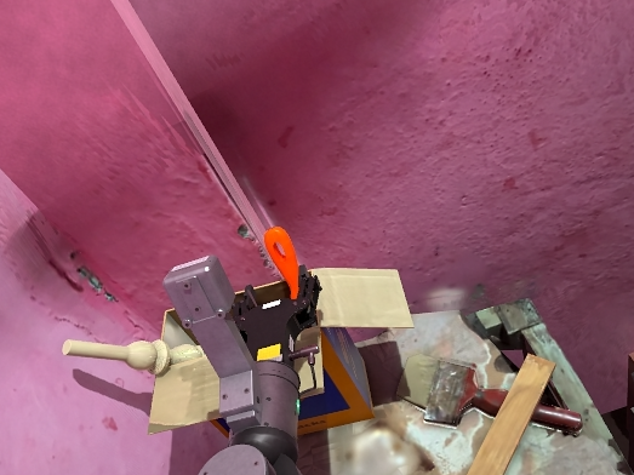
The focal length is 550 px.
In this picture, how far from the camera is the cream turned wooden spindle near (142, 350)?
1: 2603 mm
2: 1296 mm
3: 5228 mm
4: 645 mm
4: 645 mm
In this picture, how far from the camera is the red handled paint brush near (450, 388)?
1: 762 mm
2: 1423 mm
1: 762 mm
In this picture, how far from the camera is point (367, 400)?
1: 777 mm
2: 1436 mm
1: 777 mm
